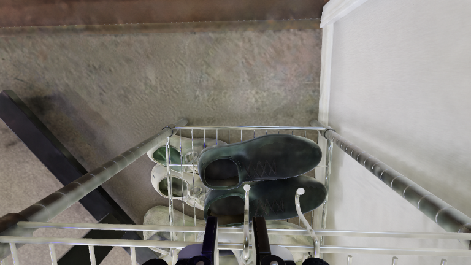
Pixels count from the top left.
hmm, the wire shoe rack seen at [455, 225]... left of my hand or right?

right

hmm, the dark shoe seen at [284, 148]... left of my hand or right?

right

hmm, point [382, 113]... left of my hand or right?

right

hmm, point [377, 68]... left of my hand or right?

right

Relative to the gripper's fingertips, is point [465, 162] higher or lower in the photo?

higher

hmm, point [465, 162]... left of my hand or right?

right

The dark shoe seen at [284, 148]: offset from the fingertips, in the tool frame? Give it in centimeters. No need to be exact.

right by 11 cm / down by 6 cm / forward by 37 cm

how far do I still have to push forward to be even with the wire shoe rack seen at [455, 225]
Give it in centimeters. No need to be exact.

approximately 4 cm

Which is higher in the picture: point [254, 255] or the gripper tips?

the gripper tips

